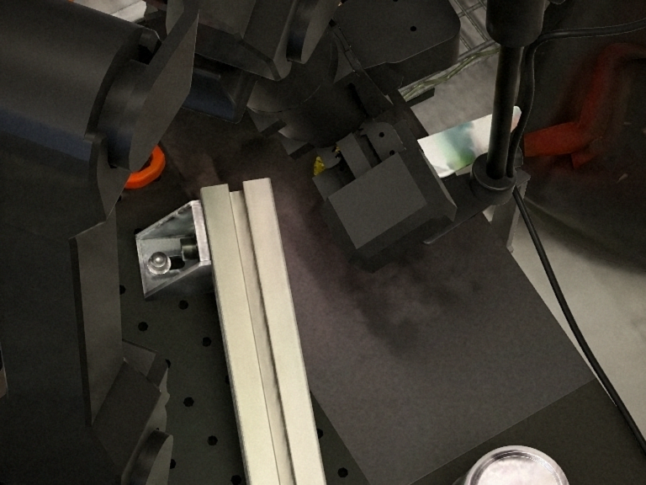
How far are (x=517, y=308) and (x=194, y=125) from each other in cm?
21.6

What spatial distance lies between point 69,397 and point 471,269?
14.21 inches

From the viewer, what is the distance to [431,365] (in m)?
1.043

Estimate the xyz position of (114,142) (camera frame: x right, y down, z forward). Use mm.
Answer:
(-66, -32, 598)

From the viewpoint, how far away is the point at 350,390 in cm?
103.5

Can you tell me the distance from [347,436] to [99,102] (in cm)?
46.6

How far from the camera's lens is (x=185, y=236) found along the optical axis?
1.054 meters

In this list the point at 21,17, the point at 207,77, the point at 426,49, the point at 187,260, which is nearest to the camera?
the point at 21,17

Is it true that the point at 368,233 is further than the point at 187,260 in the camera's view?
No

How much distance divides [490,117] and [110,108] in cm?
53.7

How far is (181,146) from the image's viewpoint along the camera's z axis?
109.5cm

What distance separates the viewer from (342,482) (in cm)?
100.2

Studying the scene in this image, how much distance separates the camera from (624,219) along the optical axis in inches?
70.75

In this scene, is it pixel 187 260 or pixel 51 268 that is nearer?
pixel 51 268

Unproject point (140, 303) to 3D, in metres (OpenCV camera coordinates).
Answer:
(-0.100, 0.034, 1.041)

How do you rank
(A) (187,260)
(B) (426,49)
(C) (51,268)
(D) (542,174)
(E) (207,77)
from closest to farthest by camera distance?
(C) (51,268)
(E) (207,77)
(B) (426,49)
(A) (187,260)
(D) (542,174)

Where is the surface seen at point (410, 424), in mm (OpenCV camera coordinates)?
(47, 99, 1028)

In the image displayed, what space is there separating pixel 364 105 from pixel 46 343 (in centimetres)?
29.5

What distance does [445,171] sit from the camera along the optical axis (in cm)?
109.0

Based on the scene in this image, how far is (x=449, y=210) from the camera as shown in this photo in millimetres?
976

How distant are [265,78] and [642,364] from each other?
41.18 inches

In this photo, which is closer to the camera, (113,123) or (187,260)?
(113,123)

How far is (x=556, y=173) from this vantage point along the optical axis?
1.750 metres
